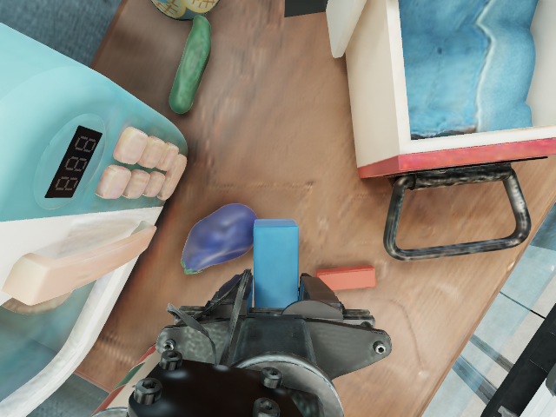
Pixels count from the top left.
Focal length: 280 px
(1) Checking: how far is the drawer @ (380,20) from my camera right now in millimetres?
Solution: 154 mm
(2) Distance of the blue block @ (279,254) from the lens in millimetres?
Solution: 175 mm
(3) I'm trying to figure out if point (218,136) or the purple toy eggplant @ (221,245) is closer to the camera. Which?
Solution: the purple toy eggplant @ (221,245)
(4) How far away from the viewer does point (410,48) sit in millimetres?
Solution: 184 mm
